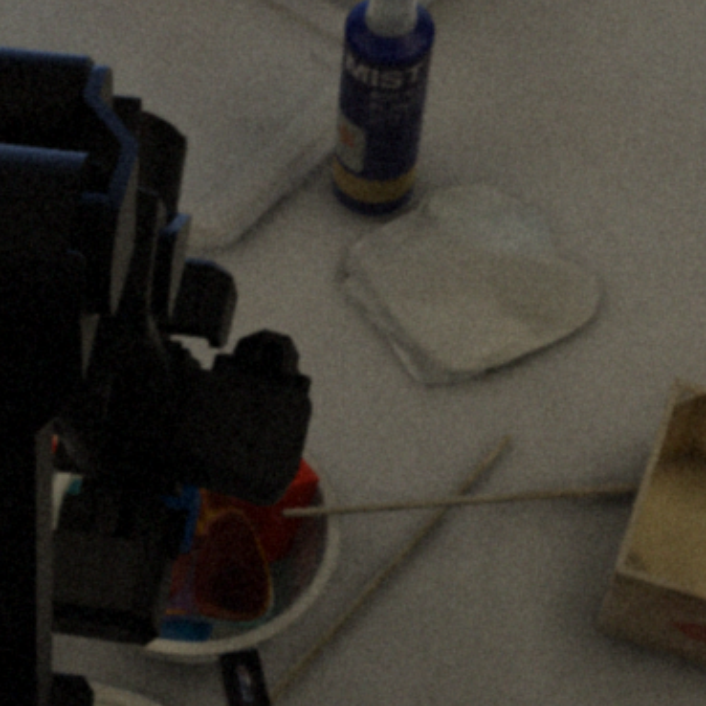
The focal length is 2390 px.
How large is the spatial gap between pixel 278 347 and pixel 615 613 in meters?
0.29

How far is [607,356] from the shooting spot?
138.6 centimetres

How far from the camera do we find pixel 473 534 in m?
1.31

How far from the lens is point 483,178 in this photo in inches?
57.48

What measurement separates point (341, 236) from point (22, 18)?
25.8 cm

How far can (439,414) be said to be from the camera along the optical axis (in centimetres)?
135.4

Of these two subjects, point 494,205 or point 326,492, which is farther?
point 494,205

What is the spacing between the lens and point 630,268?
4.677ft

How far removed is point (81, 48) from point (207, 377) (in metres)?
0.49

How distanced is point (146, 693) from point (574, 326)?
0.34 metres

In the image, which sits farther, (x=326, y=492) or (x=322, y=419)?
(x=322, y=419)

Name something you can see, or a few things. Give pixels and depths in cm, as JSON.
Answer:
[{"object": "white napkin", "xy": [452, 320], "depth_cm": 137.6}]

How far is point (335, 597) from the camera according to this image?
1.28 meters

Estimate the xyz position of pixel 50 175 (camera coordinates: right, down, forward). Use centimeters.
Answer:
(-8.6, -5.0, 67.5)

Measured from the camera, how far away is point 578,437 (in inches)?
53.18

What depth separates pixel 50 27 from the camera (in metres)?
1.50

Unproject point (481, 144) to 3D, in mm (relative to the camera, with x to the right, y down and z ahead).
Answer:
(78, -128, 1476)
